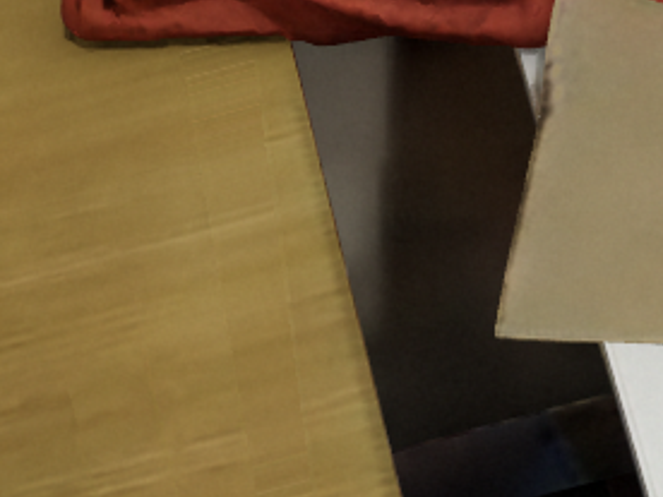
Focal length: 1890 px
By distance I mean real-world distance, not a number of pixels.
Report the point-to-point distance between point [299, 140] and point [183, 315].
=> 9.9cm.
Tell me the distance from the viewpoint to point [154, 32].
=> 82.5cm.
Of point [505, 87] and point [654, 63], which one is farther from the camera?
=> Point [505, 87].
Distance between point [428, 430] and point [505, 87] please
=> 33.2cm.
